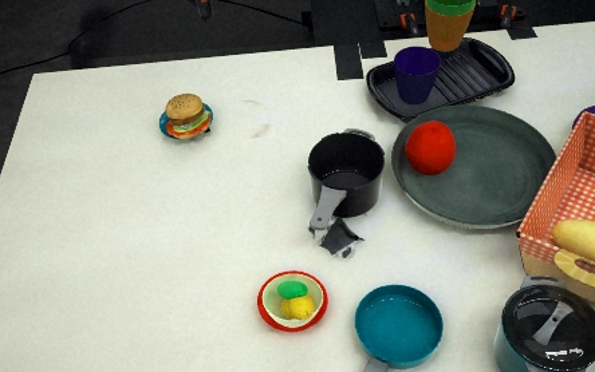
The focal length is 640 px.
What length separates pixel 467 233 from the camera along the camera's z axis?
3.153 ft

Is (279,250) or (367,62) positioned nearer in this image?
(279,250)

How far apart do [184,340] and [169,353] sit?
0.026 metres

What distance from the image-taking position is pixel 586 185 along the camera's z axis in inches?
39.18

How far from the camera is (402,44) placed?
49.44 inches

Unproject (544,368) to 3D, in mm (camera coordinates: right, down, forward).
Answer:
(278, 206, 735)

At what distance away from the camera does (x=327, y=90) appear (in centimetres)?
118.3

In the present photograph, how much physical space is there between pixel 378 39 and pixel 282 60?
0.229 m

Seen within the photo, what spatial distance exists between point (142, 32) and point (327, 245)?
1.970 meters

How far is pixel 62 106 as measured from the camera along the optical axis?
1199mm

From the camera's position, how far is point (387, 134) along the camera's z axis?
1.102 metres

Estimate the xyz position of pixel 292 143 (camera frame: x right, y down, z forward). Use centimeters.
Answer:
(-0.8, -7.3, 110.0)

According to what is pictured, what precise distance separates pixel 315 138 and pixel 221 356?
0.421 m

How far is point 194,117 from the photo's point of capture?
1.075m

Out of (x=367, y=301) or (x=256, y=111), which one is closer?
(x=367, y=301)

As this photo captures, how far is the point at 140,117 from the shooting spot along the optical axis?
116.7 centimetres

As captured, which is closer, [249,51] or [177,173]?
[177,173]
